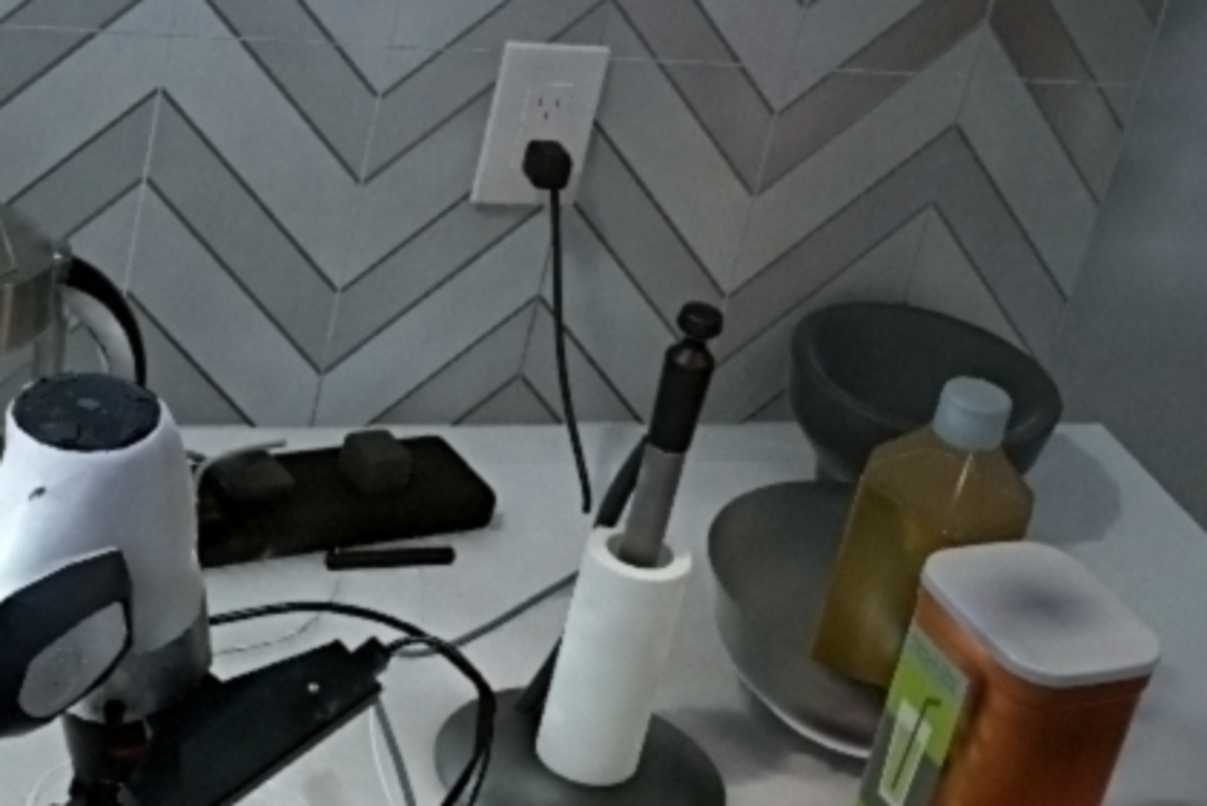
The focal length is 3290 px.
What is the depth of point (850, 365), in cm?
243.5
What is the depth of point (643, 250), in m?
2.352
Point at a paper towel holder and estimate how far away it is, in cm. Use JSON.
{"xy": [577, 787], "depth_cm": 198.7}
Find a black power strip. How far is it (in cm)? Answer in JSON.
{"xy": [420, 497], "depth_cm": 220.6}
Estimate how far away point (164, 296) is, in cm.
220.1
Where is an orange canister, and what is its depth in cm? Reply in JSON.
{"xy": [987, 718], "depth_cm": 187.2}
